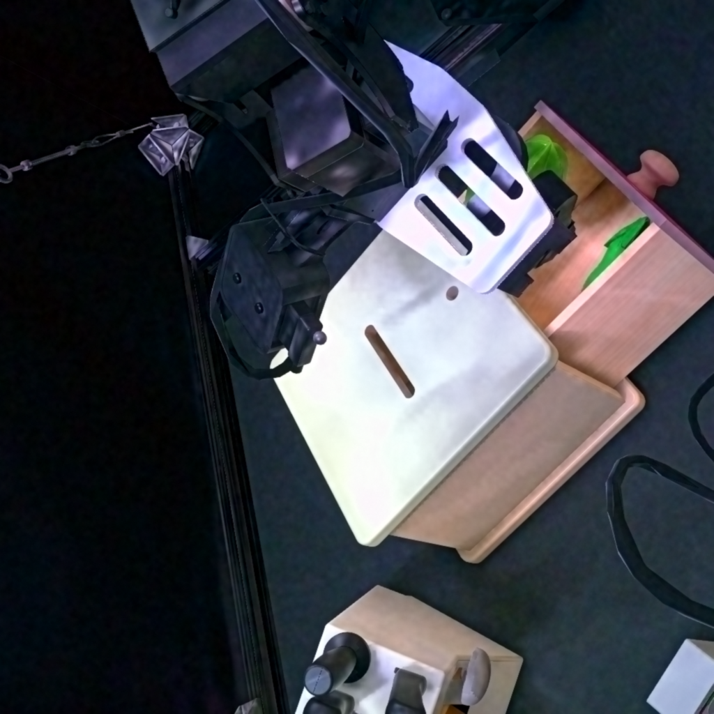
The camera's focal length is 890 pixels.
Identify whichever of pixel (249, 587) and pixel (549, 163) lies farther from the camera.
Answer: pixel (249, 587)
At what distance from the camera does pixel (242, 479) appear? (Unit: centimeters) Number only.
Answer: 73
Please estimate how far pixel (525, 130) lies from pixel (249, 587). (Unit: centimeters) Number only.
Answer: 38
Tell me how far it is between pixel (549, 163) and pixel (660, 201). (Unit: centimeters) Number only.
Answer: 15
